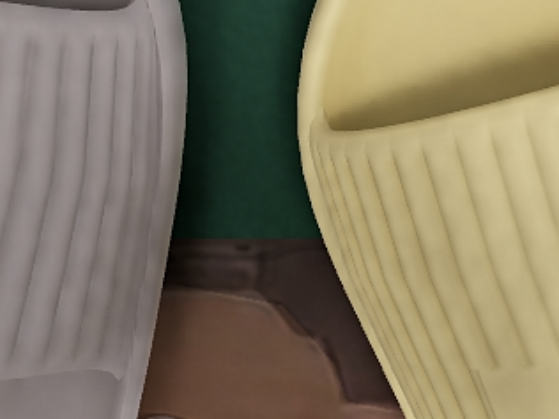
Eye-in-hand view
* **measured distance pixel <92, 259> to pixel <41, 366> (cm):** 2.7
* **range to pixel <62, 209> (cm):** 17.1
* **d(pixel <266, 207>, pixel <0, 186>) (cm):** 7.3
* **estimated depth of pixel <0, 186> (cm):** 16.3
